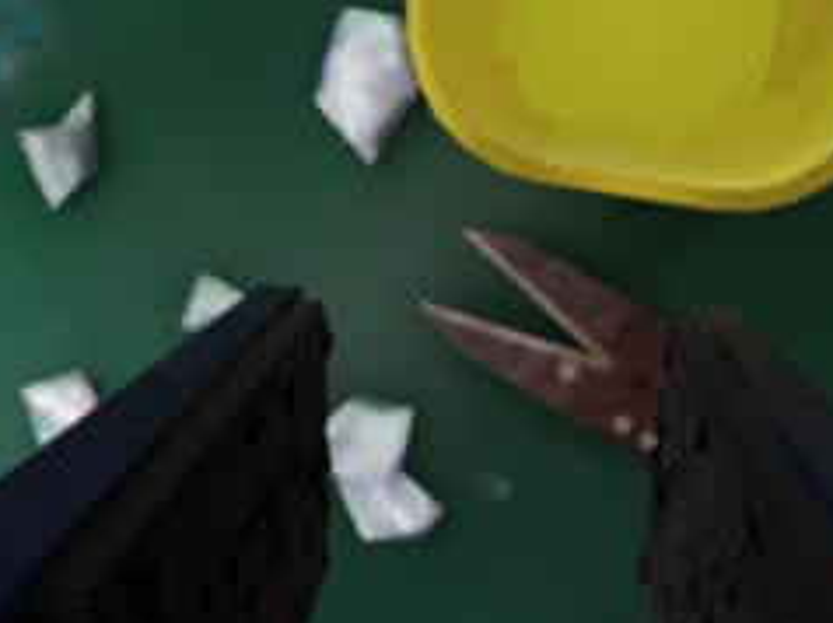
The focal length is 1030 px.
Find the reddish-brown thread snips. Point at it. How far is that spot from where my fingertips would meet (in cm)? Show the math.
Where the fingertips would meet: at (491, 448), depth ≈ 9.0 cm
Reddish-brown thread snips: at (617, 365), depth ≈ 16.8 cm
Forward = object depth − fingertip depth = 16.8 − 9.0 = 7.8 cm
Right of the fingertips ≈ 2.1 cm
Down from the fingertips ≈ -1.1 cm
Total distance = √(forward² + right² + down²) = √(7.8² + 2.1² + (-1.1)²) = 8.2 cm
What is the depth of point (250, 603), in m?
0.063
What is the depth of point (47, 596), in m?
0.039
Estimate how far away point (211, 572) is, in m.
0.055
